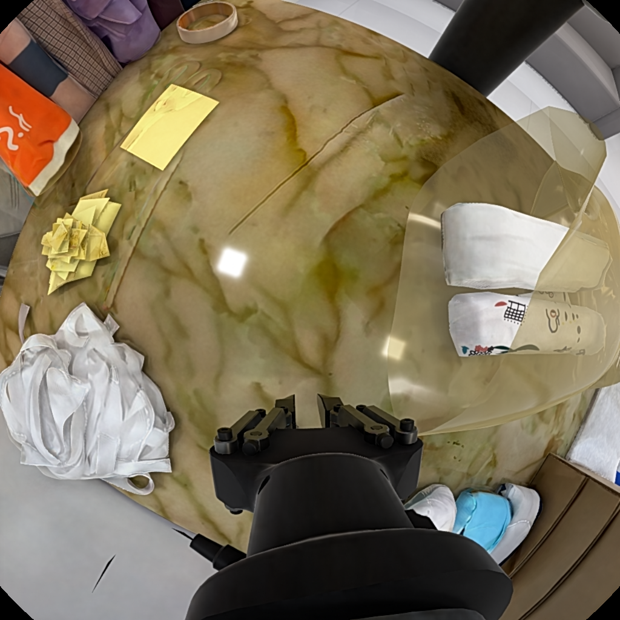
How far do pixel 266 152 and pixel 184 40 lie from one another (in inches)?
9.84

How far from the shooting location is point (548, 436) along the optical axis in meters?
0.307

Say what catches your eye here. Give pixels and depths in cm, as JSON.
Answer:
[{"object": "tape roll", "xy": [203, 36], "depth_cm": 23.9}, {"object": "orange garment", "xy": [41, 160], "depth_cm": 17.0}, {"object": "rolled white shirt", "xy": [476, 257], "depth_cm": 22.5}, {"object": "brown cardboard box", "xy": [587, 478], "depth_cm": 21.6}, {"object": "yellow square sticky note", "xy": [150, 145], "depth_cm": 25.3}]

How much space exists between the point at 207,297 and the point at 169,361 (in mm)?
79

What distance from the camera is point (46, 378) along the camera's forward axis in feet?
0.611

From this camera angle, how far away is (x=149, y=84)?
250 mm

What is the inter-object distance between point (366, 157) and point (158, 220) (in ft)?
0.757

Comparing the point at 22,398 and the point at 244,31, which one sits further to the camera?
the point at 244,31

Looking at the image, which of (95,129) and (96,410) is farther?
(95,129)

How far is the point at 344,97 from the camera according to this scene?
269 mm

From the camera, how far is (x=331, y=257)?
0.274m

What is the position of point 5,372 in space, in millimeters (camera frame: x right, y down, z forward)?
(-316, 65, 170)

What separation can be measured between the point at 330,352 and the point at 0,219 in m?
0.557

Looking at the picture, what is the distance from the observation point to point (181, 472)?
10.62 inches

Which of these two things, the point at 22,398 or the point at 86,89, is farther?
the point at 86,89

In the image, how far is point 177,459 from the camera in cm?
26.9

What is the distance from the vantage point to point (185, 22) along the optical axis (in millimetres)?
237

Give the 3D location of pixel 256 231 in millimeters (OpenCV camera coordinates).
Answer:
(-52, -76, 268)
